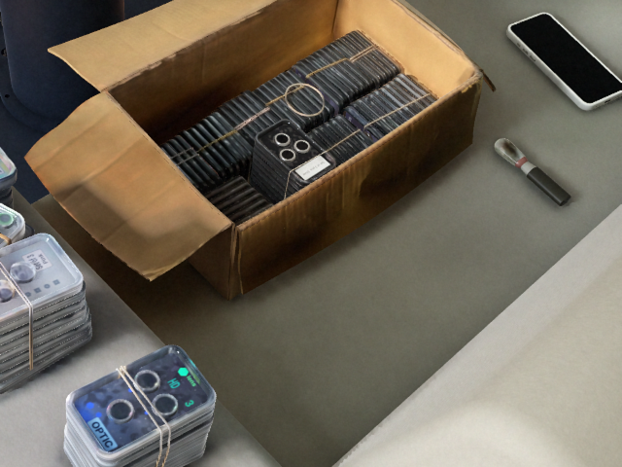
> The spot at (39, 417) and the white smartphone at (531, 35): distance?
Options: 28.6 cm | 51.2 cm | 91.8 cm
91.8 cm
> Check whether the distance from the camera to the white smartphone at (531, 35) exceeds 70 cm.
Options: Yes | No
Yes
> For this image, determine the depth of the spot at (83, 33).
Options: 227.4 cm | 126.4 cm
126.4 cm
> Say the depth of the spot at (589, 465).
Options: 51.8 cm | 92.4 cm
51.8 cm
